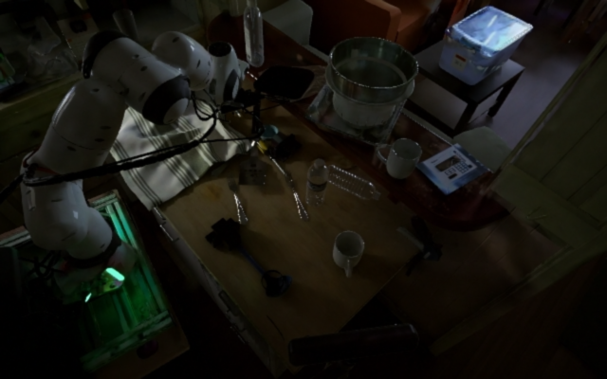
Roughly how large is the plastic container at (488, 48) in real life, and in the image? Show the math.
Physical size: about 55.7 cm
Edge pixels: (453, 74), (503, 11)
Size in pixels = sqrt((503 - 453)^2 + (74 - 11)^2) = 80 px
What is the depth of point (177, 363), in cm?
173.3
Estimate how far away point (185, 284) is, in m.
1.959
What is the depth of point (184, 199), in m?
1.185
